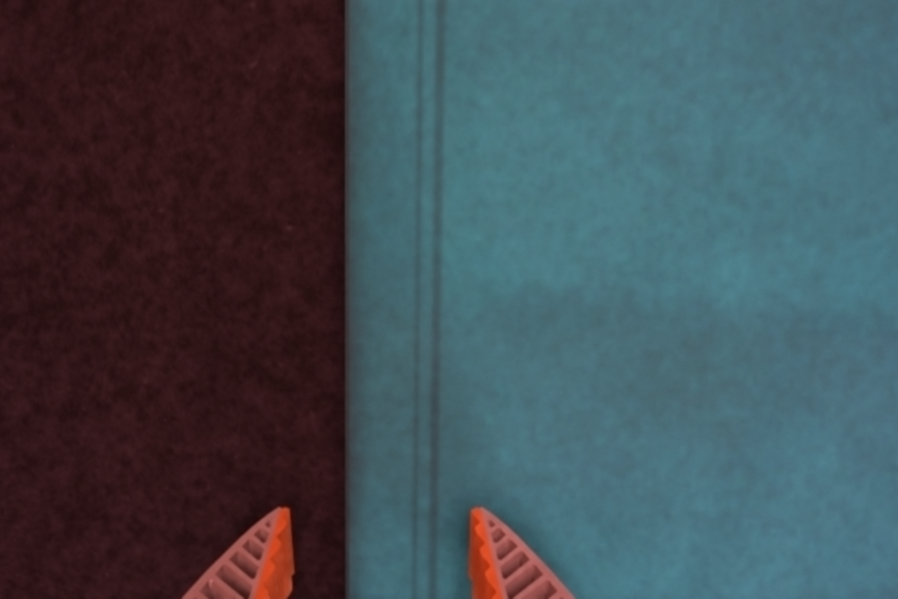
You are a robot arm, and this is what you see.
Compared with the jaws, the point at (263, 512) is off to the left.
The lateral correction needed for the point at (824, 121) is to the right.
From the fingertips, the distance to the point at (236, 8) comes to 11.0 cm.
The camera sees the point at (263, 512) at a depth of 11.7 cm.
From where the picture was taken, the point at (824, 121) is about 9.7 cm away.
